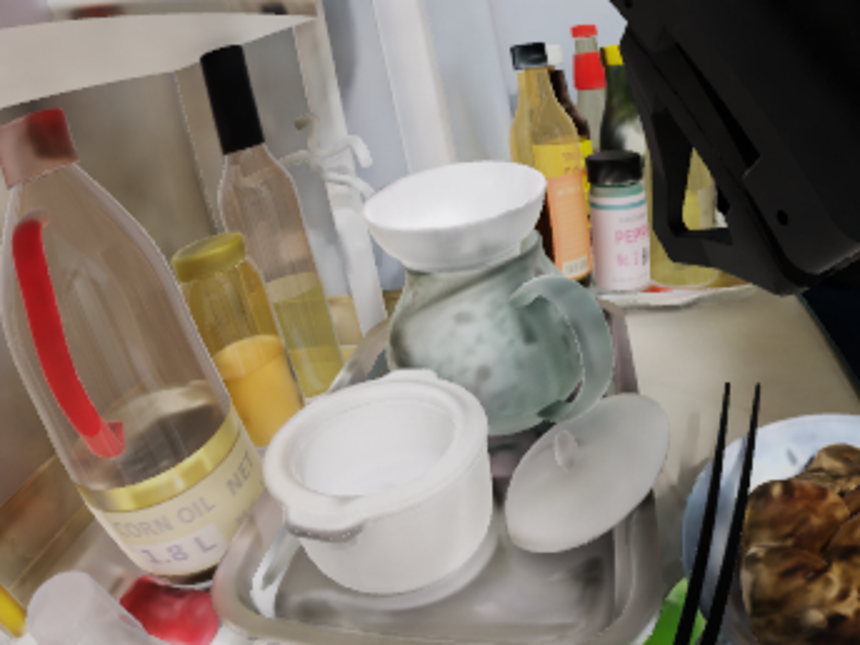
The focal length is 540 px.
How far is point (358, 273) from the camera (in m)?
0.46
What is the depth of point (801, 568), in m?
0.18
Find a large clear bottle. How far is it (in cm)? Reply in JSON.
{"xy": [121, 293], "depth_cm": 21.5}
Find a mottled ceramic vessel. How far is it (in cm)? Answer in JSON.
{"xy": [551, 336], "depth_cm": 30.6}
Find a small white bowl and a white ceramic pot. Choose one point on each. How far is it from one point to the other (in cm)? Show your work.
Small white bowl: pixel (451, 218), depth ≈ 37.2 cm
White ceramic pot: pixel (398, 526), depth ≈ 21.5 cm
Difference across the image ≈ 15.9 cm
Depth difference = 37.2 - 21.5 = 15.7 cm
Distance = √(difference across the image² + depth difference²) = √(15.9² + 15.7²) = 22.3 cm
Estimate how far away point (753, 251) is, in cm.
9.4
